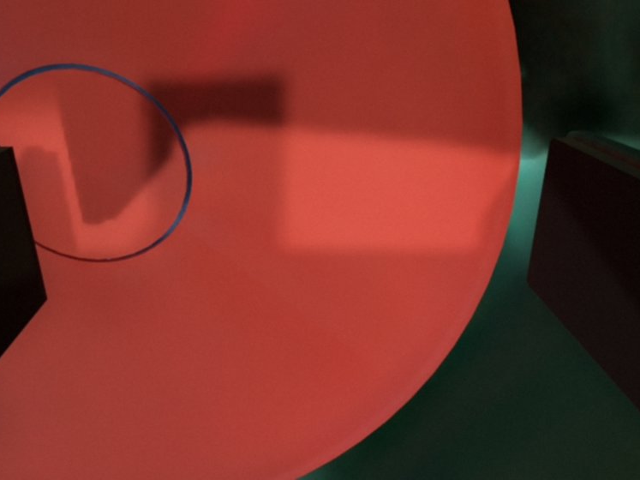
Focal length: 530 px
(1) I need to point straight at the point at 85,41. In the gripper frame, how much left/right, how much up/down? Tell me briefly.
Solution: Shift 3.8 cm left and 2.9 cm up.
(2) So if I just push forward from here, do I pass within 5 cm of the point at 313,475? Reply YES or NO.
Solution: NO
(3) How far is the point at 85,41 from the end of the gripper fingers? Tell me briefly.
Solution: The gap is 5.2 cm.
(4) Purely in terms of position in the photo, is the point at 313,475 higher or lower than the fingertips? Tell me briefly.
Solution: The point at 313,475 is lower in the photo.
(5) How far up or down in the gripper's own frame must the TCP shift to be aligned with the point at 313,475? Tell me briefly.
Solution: It's 9.2 cm down.
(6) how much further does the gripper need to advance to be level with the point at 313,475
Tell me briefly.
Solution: 2.9 cm more.
